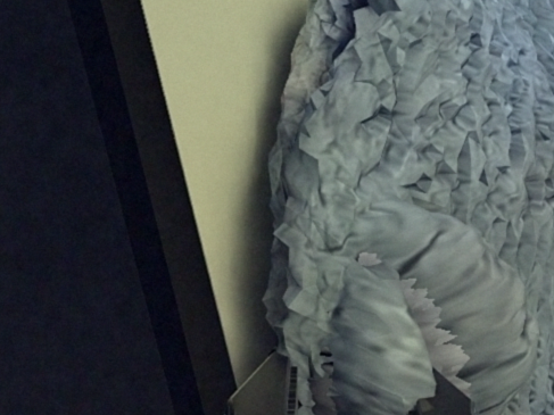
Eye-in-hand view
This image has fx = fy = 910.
range to point (68, 133) ... 976mm
distance from camera to point (220, 359) ... 148mm
point (85, 173) behind point (338, 71) (depth) ... 858mm
range to point (391, 129) ... 125mm
point (358, 138) depth ... 122mm
point (350, 304) distance from lens ... 116mm
real distance point (350, 304) to point (391, 129) ... 26mm
